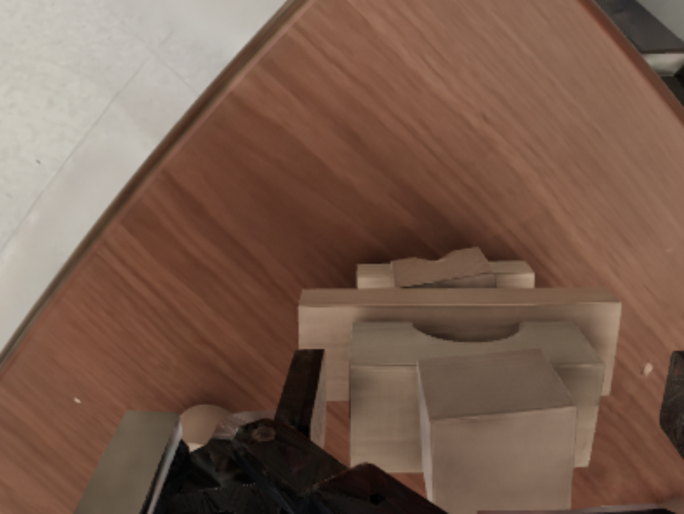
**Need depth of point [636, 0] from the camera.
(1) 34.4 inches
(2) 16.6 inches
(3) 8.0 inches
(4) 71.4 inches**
(1)

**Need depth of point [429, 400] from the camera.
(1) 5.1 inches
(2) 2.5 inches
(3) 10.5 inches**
(1)

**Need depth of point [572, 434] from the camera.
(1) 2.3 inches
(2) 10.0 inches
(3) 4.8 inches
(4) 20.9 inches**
(3)

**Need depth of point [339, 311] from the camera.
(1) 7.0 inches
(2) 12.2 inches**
(1)

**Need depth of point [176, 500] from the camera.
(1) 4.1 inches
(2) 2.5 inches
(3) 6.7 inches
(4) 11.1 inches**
(1)

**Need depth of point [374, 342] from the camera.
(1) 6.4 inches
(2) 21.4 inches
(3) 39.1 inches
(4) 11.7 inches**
(1)

